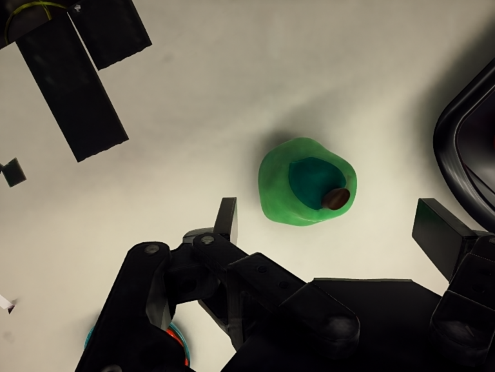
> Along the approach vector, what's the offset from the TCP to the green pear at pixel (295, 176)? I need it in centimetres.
3.1
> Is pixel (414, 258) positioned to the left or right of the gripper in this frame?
right
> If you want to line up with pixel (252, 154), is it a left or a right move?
left
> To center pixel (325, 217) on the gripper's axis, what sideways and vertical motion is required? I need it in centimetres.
right: 0.9, down: 1.9
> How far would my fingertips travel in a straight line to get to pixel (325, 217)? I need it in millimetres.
30
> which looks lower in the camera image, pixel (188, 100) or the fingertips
the fingertips
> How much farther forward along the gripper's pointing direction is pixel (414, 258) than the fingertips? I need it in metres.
0.083
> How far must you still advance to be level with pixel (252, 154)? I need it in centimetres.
10.3
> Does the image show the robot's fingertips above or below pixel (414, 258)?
above
